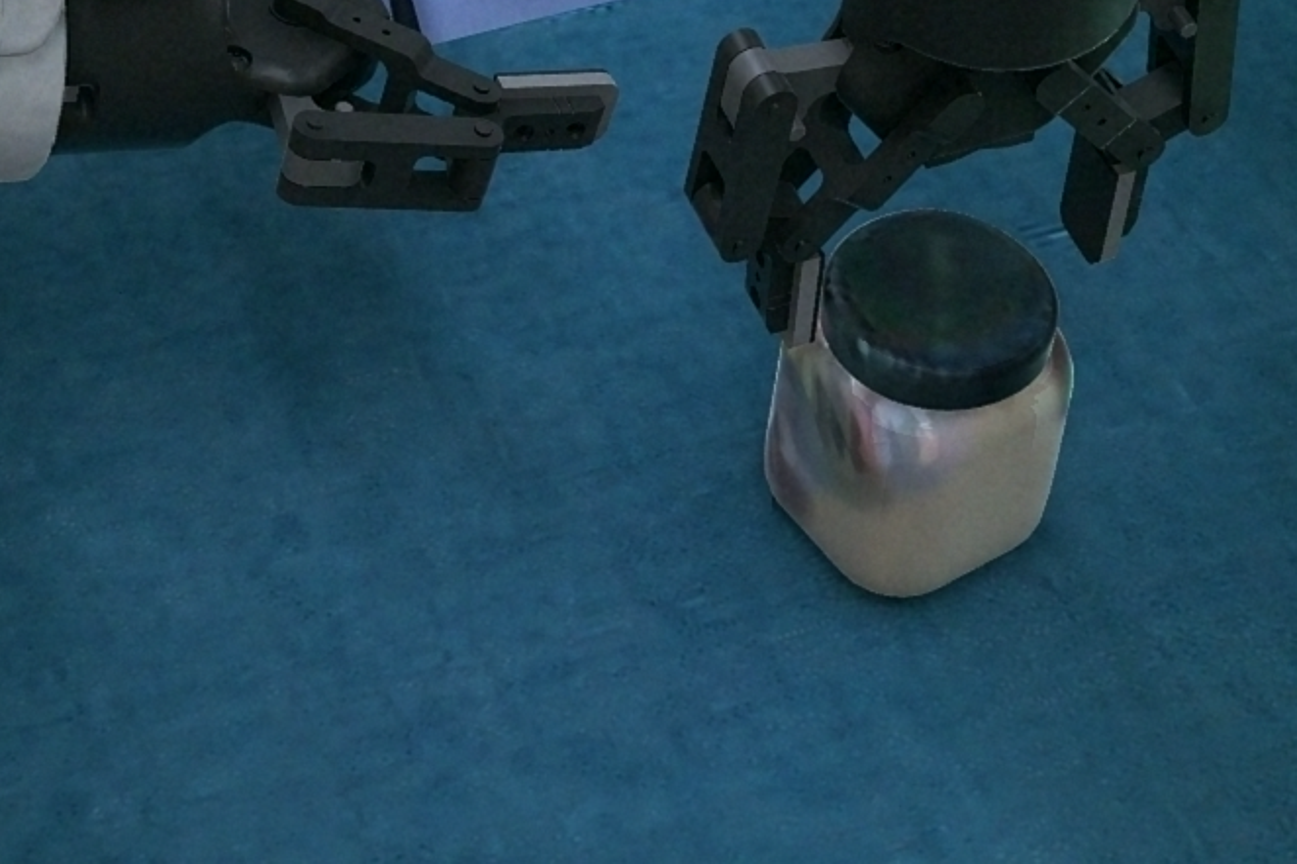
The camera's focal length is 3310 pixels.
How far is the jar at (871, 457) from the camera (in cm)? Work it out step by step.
Real size: about 8.6 cm
Edge pixels: (764, 453), (1056, 465)
Size in the image = sqrt((1056 - 764)^2 + (465 - 453)^2) = 292 px
Depth = focal length * real size / size in the image = 3310 * 8.6 / 292 = 97.5 cm
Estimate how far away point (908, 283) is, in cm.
93.2
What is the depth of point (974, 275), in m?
0.93
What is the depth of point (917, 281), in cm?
93.2
